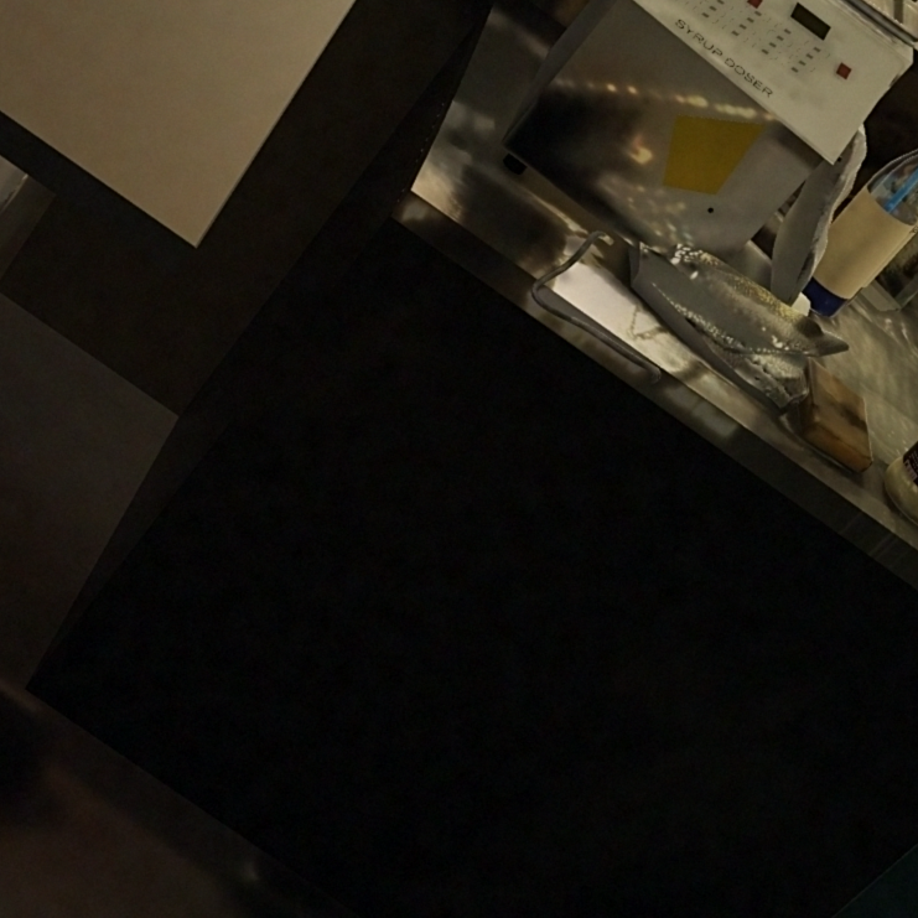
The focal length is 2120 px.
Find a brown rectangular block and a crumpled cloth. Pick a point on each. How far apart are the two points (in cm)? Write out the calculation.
Brown rectangular block: pixel (846, 423), depth ≈ 241.2 cm
Crumpled cloth: pixel (757, 301), depth ≈ 237.6 cm
Gap in the image plane ≈ 17.7 cm
Depth gap = 241.2 - 237.6 = 3.6 cm
Total distance = sqrt(gap in the image plane^2 + depth gap^2) = sqrt(17.7^2 + 3.6^2) = 18.1 cm
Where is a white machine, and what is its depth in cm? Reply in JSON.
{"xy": [644, 120], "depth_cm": 238.9}
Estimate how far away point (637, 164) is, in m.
2.412
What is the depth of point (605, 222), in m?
2.451
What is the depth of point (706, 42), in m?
2.227
